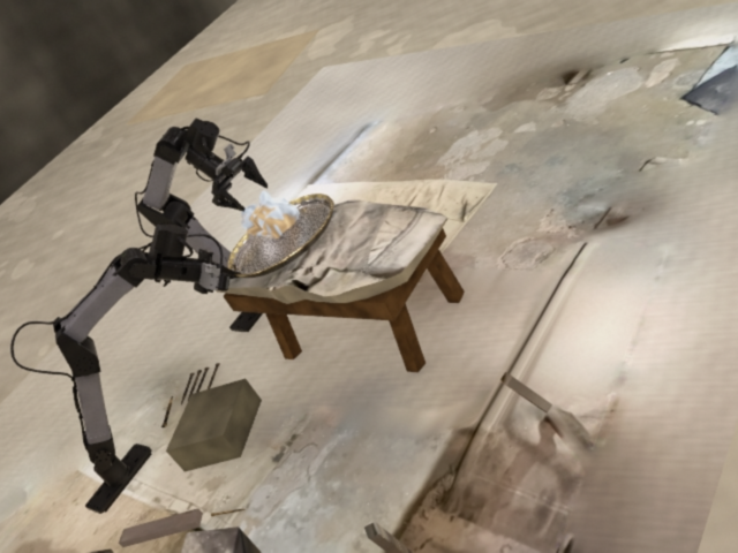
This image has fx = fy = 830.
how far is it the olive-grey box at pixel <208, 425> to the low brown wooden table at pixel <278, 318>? About 0.33 meters.
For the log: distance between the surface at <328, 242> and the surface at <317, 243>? About 0.03 meters.
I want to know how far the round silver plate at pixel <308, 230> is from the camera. About 2.05 meters.
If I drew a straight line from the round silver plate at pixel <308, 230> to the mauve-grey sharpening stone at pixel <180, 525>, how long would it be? About 0.75 meters.
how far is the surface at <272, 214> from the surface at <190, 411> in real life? About 0.53 meters.
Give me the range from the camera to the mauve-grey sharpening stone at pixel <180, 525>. About 1.88 meters.
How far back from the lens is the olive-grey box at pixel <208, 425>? About 2.01 meters.
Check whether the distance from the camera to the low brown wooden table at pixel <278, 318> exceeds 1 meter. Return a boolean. True
